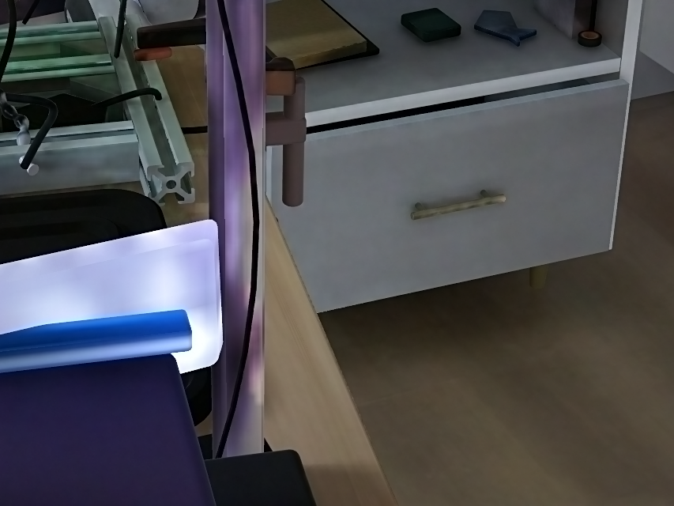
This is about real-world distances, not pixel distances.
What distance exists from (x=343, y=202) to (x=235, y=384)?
4.161ft

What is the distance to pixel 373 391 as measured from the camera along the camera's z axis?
243.9cm

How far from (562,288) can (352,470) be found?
1531 millimetres

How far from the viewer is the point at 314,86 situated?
7.631 feet

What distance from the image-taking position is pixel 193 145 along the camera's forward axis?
1537 millimetres

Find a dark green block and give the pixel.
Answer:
(420,26)

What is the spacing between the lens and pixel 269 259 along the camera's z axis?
138.7 centimetres

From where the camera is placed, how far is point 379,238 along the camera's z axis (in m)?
2.375

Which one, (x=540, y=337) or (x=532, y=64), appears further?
(x=540, y=337)

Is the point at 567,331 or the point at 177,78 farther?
the point at 567,331

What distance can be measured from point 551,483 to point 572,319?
0.379 metres

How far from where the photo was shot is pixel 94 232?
139.0 cm

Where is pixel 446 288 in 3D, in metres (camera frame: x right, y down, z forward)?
(0.162, 0.052, 2.663)

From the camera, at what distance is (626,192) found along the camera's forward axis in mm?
2918

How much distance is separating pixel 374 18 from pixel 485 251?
14.18 inches

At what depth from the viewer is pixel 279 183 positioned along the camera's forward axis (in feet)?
7.436

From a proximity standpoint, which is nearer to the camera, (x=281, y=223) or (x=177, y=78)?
(x=177, y=78)

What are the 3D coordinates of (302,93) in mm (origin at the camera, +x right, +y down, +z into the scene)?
(-31, -144, 1628)
